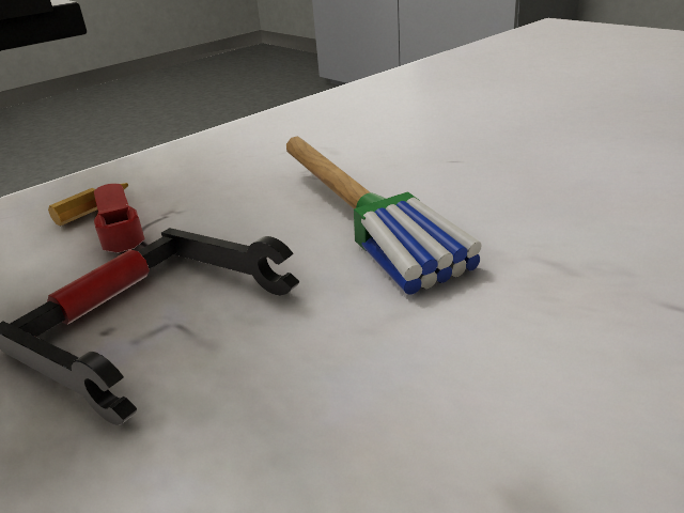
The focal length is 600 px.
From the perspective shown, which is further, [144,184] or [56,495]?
[144,184]

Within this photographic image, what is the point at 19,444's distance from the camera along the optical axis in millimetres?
207

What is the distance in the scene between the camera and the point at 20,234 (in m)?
0.343

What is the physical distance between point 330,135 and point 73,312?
0.241 m

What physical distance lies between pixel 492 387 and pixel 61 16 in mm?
645

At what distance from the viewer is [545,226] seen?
307 millimetres

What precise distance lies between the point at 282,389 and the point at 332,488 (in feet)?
0.157

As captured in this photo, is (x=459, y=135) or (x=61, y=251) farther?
(x=459, y=135)

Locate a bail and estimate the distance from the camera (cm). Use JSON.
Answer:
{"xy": [74, 369], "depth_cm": 20.7}

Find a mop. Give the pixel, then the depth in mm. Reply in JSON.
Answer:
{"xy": [377, 220], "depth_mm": 282}

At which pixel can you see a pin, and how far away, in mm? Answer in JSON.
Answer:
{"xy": [70, 213], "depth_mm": 346}

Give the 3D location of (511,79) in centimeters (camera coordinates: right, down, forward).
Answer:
(14.9, -15.5, 52.8)

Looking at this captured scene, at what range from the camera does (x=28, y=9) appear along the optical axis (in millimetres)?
618

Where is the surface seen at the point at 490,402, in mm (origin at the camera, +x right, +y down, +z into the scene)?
(51, 50, 208)

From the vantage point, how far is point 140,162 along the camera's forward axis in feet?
1.393

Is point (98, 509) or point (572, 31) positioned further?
point (572, 31)

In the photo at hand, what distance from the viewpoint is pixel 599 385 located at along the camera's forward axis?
0.211 meters

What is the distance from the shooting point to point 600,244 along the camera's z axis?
0.289m

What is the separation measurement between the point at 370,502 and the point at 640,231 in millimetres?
201

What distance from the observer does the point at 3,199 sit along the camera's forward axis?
38.8 cm
